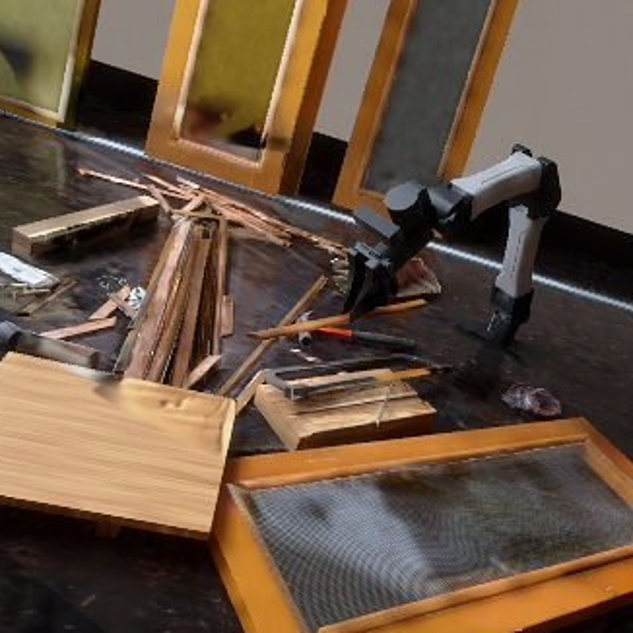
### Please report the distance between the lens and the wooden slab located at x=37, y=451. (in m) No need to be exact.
Along the camera's viewing axis, the wooden slab located at x=37, y=451 is 0.9 m out.

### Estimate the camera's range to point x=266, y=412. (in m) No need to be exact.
From the viewpoint of this photo, point x=266, y=412 is 1.2 m away.

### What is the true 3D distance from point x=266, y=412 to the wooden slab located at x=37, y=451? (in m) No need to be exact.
The vector from point x=266, y=412 to the wooden slab located at x=37, y=451 has a length of 0.4 m.

